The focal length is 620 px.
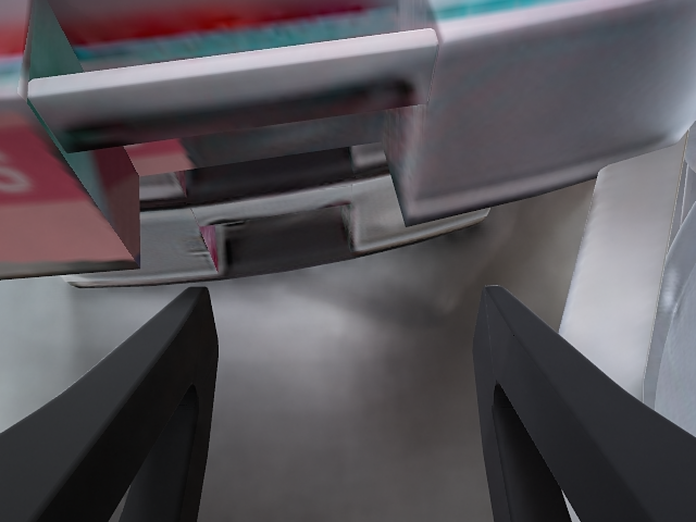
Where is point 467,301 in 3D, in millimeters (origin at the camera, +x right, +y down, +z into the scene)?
(43, 15, 225)

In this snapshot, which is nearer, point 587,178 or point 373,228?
point 587,178

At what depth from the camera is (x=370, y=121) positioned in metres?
0.12

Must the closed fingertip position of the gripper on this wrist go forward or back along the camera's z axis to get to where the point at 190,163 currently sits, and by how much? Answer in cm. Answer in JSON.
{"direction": "forward", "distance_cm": 1.9}

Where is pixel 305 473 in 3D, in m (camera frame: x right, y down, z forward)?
(-0.014, 0.068, 0.199)

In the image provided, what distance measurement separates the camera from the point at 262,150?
0.388 feet

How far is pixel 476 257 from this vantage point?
0.23 m

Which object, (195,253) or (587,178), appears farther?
(195,253)

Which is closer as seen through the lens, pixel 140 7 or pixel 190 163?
pixel 140 7

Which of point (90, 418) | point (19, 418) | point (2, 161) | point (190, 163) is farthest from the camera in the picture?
point (19, 418)

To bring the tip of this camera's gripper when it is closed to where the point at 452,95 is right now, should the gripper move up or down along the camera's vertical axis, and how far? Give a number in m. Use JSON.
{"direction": "up", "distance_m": 0.031}

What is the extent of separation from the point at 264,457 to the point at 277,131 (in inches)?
4.87

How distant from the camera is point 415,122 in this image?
93mm

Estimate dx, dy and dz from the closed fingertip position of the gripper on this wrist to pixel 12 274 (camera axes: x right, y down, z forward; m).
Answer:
(-0.057, -0.006, 0.009)

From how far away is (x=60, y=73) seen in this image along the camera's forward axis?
8.2cm

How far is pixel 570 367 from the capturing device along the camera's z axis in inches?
2.69

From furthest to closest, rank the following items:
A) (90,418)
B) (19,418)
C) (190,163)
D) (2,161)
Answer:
1. (19,418)
2. (190,163)
3. (2,161)
4. (90,418)

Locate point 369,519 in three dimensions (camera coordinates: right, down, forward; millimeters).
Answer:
(7, 80, 193)

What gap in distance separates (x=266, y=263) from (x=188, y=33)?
0.14 metres

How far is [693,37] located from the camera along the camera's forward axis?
0.09 m

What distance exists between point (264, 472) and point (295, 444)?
0.042 ft

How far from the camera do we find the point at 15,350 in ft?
0.70

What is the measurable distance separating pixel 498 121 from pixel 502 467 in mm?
49

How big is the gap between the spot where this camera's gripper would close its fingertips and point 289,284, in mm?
130

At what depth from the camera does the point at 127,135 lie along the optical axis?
0.08 metres

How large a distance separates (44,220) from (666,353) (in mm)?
177

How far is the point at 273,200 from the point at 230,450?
8.2 cm
